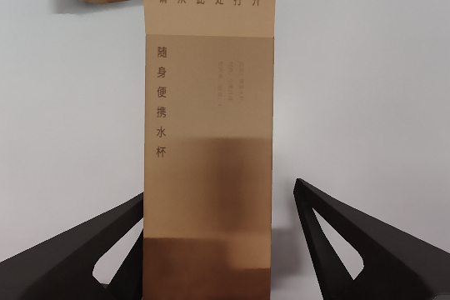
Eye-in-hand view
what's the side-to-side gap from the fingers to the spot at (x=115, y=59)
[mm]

100 millimetres left.

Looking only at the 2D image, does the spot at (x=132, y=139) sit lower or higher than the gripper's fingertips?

Higher.

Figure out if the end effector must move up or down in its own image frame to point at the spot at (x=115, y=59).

Up.

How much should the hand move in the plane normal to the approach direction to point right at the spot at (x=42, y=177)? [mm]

163 millimetres left / 11 millimetres down.

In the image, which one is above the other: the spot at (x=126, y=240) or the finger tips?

The finger tips.

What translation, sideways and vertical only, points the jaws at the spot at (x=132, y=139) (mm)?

87 millimetres left / 17 millimetres up.

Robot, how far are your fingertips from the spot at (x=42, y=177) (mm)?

165 millimetres.

